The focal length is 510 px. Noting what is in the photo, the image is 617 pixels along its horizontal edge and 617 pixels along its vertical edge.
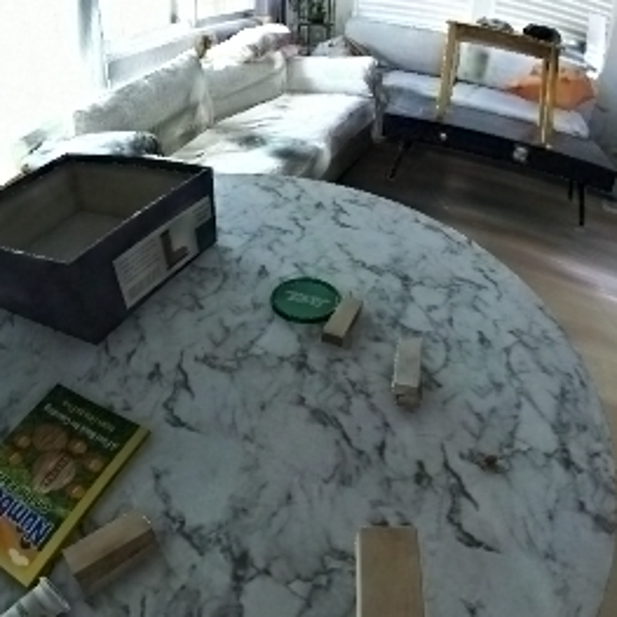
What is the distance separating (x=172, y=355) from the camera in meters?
0.551

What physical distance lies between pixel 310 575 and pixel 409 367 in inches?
9.17

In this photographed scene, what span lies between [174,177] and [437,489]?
55.5cm

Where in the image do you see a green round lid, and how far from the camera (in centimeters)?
(306,299), 62.9 centimeters

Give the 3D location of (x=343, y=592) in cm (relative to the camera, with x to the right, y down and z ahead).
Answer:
(2.8, 21.7, 34.4)

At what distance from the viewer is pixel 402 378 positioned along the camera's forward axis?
489mm

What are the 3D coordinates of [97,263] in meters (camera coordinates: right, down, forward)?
(-0.231, -0.057, 0.527)

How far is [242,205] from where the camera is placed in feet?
2.767

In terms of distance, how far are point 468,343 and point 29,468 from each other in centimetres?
49.9

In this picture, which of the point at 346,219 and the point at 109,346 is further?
the point at 346,219

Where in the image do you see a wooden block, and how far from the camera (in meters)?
[381,571], 0.176 meters

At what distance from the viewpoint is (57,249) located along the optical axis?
0.736 m

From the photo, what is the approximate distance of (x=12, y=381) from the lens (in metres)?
0.516

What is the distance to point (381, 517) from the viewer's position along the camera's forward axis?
39.9 centimetres

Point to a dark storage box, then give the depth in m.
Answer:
(62, 266), 0.493 m

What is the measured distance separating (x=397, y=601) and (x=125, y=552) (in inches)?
10.44

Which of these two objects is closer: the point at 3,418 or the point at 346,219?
the point at 3,418

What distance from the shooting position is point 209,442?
0.457 m

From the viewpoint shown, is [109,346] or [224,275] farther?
[224,275]

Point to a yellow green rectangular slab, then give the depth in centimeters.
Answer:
(50, 475), 41.0 centimeters

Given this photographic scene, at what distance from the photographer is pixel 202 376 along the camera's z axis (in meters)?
0.526
